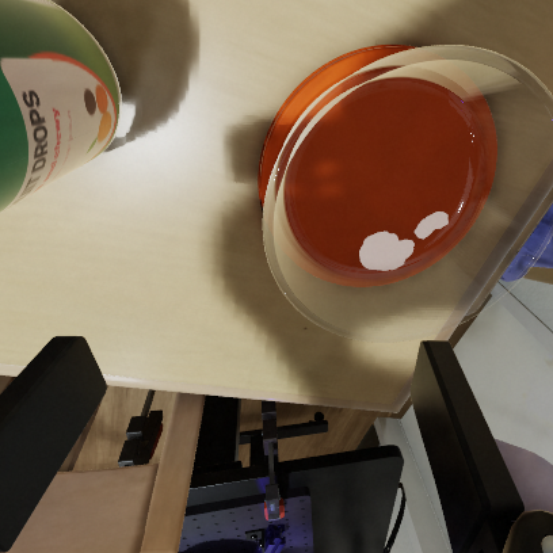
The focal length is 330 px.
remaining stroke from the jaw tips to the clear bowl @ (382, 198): 12.8 cm
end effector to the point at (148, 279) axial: 12.1 cm
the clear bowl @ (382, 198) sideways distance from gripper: 6.1 cm right
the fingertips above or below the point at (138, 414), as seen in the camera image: Above
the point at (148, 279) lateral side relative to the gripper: Left
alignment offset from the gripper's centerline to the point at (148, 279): 10.2 cm left, 6.3 cm down
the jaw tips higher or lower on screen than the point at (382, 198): Lower
